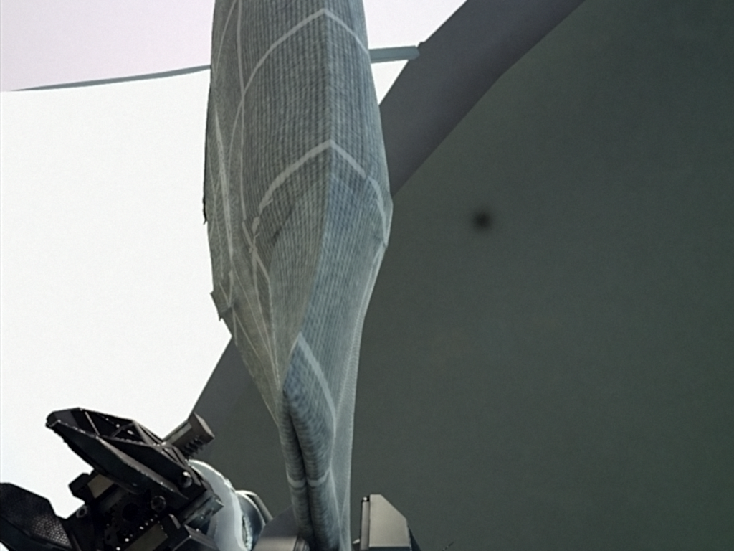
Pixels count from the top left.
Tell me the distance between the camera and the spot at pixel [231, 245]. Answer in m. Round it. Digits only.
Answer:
0.20
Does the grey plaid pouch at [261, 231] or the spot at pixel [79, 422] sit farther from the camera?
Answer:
spot at pixel [79, 422]
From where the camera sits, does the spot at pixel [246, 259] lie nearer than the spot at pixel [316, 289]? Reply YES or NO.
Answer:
NO.
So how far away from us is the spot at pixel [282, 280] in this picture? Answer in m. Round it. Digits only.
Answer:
0.12
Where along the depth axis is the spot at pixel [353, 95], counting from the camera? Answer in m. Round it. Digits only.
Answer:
0.14
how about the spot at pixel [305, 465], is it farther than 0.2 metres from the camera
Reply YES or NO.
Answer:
NO.
